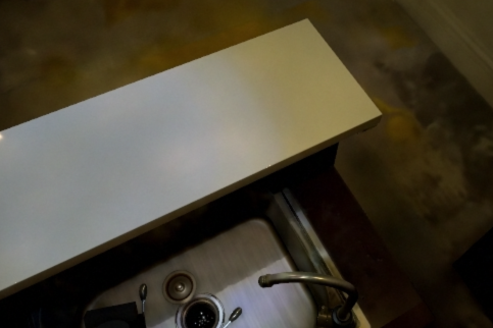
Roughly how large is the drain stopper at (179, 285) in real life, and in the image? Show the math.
Real size ≈ 7.9 cm
Opposite edges: (179, 269), (179, 304)
Size in the image = 304 − 269 = 35 px
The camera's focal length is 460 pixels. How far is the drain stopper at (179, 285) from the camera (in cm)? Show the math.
Distance from the camera = focal length × real size / size in the image = 460 × 7.9 / 35 = 103.8 cm
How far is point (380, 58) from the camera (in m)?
2.315
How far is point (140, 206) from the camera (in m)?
0.782
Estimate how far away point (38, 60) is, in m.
2.234
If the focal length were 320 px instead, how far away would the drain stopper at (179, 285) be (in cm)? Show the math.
Distance from the camera = focal length × real size / size in the image = 320 × 7.9 / 35 = 72.2 cm
